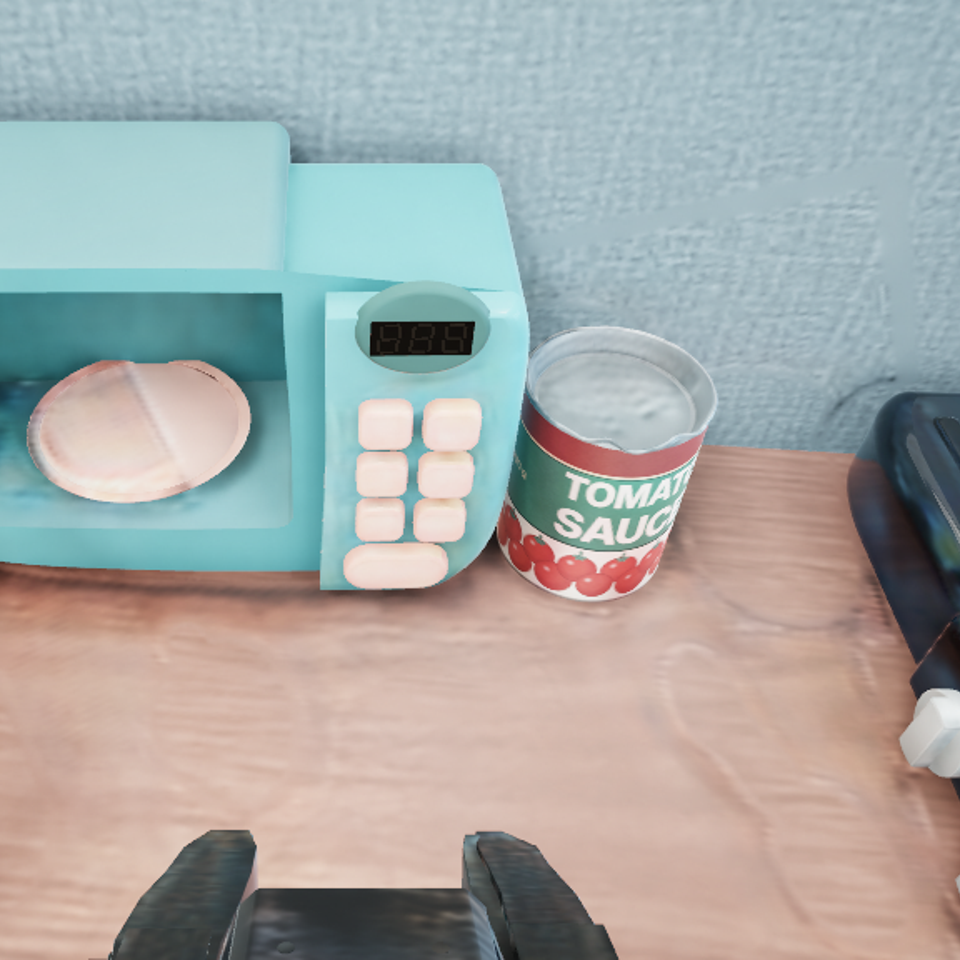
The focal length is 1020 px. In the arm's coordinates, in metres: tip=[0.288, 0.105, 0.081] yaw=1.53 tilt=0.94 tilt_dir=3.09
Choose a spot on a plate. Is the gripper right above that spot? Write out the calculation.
Plate: pixel (177, 444)
Going straight down, the gripper lands: below the image
Gap right in the image ≈ -0.067 m
Gap up in the image ≈ 0.209 m
Image right, in the arm's axes = (cos(yaw), sin(yaw)) = (cos(1.53), sin(1.53)) = (0.041, 0.999)
Image up, in the arm's axes = (-sin(yaw), cos(yaw)) = (-0.999, 0.041)
Move = gap right × image right + gap up × image up = -0.067 × (0.041, 0.999) + 0.209 × (-0.999, 0.041) = (-0.212, -0.058) m
Goal = tip + move = (0.288, 0.105) + (-0.212, -0.058) = (0.076, 0.047) m
Length of the move = √((-0.212)² + (-0.058)²) = 0.220 m
Lined up (within 0.02 m)? 0.220 ≥ 0.02, so no
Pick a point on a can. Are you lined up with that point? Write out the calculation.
Can: pixel (597, 412)
Going straight down, the gripper lands: below the image
Gap right in the image ≈ 0.087 m
Gap up in the image ≈ 0.190 m
Image right, in the arm's axes = (cos(yaw), sin(yaw)) = (cos(1.53), sin(1.53)) = (0.041, 0.999)
Image up, in the arm's axes = (-sin(yaw), cos(yaw)) = (-0.999, 0.041)
Move = gap right × image right + gap up × image up = 0.087 × (0.041, 0.999) + 0.190 × (-0.999, 0.041) = (-0.186, 0.095) m
Goal = tip + move = (0.288, 0.105) + (-0.186, 0.095) = (0.102, 0.200) m
Length of the move = √((-0.186)² + 0.095²) = 0.209 m
Lined up (within 0.02 m)? 0.209 ≥ 0.02, so no
